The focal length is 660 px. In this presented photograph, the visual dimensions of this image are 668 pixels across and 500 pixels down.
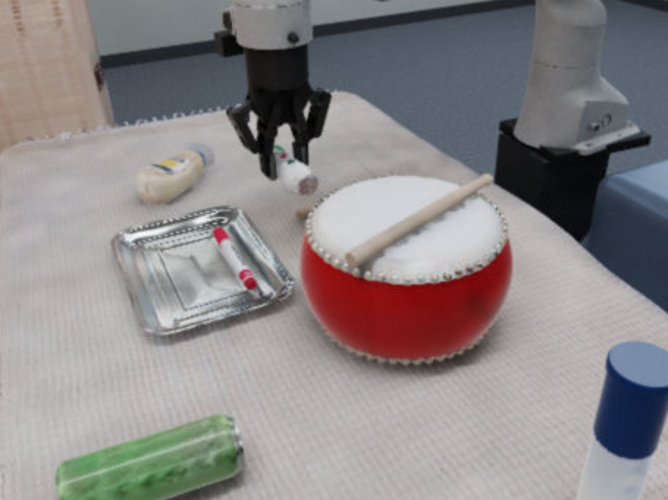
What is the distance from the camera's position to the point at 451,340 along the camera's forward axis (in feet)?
2.209

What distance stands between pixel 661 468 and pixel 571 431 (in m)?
0.080

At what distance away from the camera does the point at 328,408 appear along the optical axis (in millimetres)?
660

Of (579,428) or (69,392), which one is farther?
(69,392)

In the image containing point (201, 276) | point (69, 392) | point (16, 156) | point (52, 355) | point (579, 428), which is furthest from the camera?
point (16, 156)

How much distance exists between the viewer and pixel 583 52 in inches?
41.15

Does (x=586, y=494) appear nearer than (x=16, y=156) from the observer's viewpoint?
Yes

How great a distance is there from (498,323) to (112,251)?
20.73 inches

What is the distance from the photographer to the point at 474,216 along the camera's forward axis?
0.710 metres

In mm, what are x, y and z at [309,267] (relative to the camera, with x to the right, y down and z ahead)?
(-26, 18, 704)

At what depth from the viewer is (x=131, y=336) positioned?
763 mm

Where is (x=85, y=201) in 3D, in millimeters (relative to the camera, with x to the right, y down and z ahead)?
(-388, -76, 1043)

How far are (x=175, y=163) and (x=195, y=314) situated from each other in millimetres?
342

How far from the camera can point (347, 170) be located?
43.58 inches

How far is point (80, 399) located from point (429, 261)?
38.1 cm

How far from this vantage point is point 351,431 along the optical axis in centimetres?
63.4

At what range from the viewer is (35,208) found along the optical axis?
102.6cm

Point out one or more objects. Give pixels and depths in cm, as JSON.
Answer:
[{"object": "green can", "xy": [146, 465], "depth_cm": 54.8}, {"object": "silver metal tray", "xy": [169, 251], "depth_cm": 91.2}, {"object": "red drum", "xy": [430, 273], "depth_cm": 63.8}, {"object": "cream mayonnaise bottle", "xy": [185, 167], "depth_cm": 104.7}]
